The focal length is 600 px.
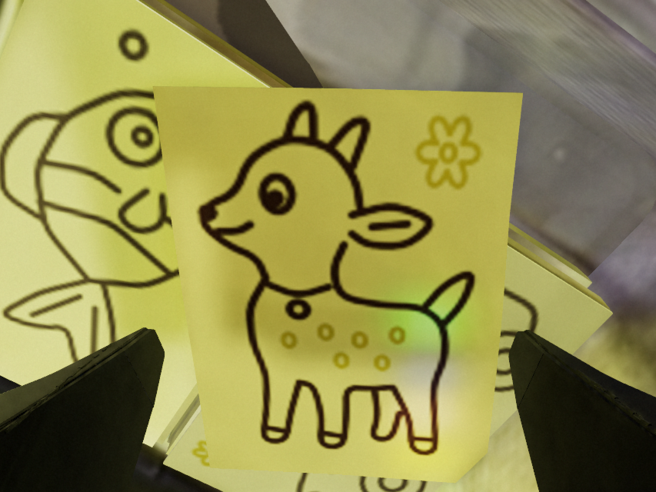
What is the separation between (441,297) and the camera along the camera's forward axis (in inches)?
6.15

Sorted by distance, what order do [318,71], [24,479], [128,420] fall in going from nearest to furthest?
[24,479] < [128,420] < [318,71]

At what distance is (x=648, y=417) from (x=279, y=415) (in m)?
0.11

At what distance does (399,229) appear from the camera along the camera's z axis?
149 millimetres

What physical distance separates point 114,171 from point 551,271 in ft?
0.38

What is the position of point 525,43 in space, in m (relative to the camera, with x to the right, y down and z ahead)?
(0.043, -0.044, 0.130)

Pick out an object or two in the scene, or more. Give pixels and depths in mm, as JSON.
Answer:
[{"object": "yellow deer card", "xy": [344, 297], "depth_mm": 158}]

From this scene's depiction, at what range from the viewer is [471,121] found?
0.448ft

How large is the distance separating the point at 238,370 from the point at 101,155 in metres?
0.07

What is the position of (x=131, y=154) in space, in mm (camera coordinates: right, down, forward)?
(-48, -22, 150)

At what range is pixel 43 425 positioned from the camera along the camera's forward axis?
9.8cm

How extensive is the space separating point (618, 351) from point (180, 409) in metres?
0.13

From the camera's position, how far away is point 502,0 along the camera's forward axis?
0.11 meters

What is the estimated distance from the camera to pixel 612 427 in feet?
0.31

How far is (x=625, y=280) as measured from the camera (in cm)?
16.0

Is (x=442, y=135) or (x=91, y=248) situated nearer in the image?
(x=442, y=135)

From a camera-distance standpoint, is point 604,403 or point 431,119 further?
point 431,119

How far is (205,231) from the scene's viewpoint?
0.15 meters
